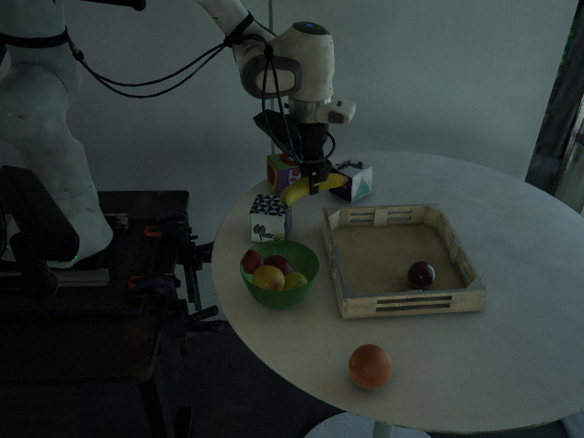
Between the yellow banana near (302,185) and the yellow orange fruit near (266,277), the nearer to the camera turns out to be the yellow orange fruit.
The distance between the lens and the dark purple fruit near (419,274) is 107.1 cm.
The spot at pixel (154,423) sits 147.3 cm from the camera.
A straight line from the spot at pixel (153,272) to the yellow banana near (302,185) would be 37.2 cm long.
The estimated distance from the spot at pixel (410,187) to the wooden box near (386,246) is 27.9 cm.
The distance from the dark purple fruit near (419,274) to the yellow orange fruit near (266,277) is 31.7 cm.
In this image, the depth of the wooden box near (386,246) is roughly 120.2 cm.
